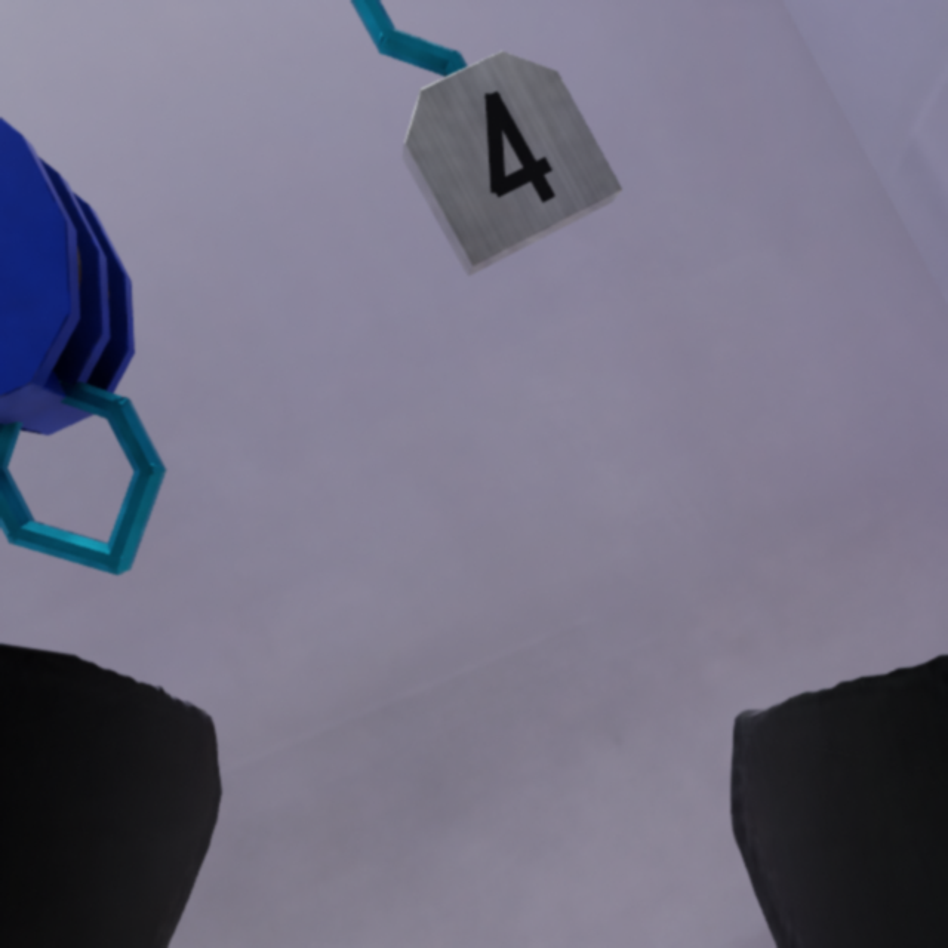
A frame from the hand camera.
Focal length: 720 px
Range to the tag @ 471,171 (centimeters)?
13.6 cm, roughly.
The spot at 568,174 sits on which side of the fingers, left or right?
Looks like right.
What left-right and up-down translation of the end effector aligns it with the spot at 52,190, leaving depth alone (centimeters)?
Slide 6.6 cm left and 4.8 cm up.
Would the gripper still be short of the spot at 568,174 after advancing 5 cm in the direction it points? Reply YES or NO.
YES
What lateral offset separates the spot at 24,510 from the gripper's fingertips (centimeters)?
About 7.6 cm left, I think.
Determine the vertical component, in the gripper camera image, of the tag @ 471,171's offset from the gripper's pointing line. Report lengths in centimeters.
That's 5.3 cm up, gripper frame.
